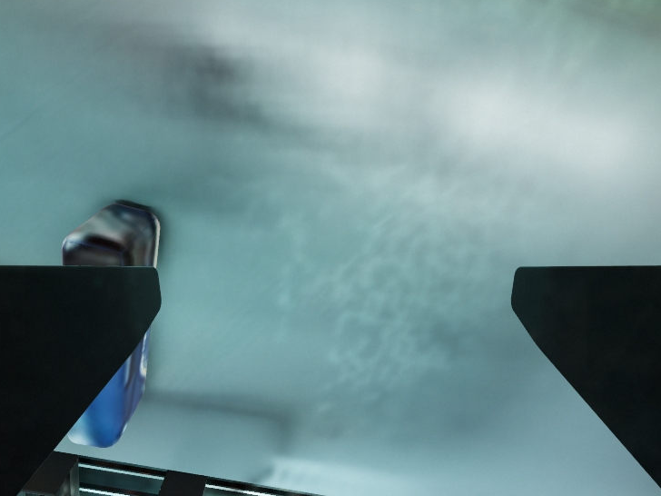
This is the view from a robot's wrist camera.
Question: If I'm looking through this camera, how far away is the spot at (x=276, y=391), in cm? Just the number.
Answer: 25.8

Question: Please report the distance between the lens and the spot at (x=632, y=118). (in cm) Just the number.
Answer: 18.2

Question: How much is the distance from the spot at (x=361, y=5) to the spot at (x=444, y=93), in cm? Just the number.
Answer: 4.9

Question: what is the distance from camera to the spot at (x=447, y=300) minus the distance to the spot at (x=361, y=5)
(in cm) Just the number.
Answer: 6.5

